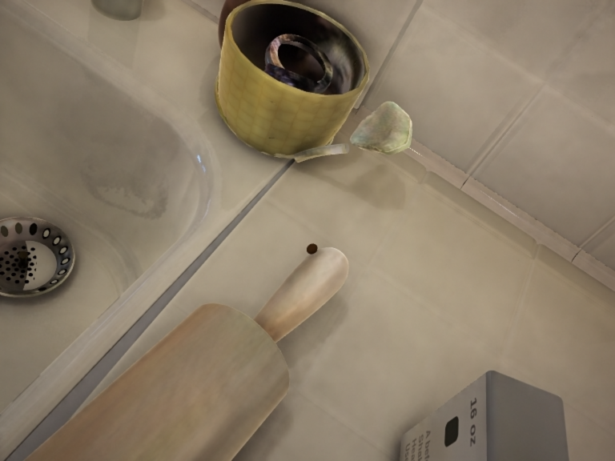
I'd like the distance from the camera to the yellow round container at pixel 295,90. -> Around 39.6 cm.
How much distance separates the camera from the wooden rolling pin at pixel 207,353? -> Estimated at 26.8 cm.
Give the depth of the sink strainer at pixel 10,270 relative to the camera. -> I'd estimate 54.3 cm.
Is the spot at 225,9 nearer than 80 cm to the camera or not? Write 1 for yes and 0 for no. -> 1
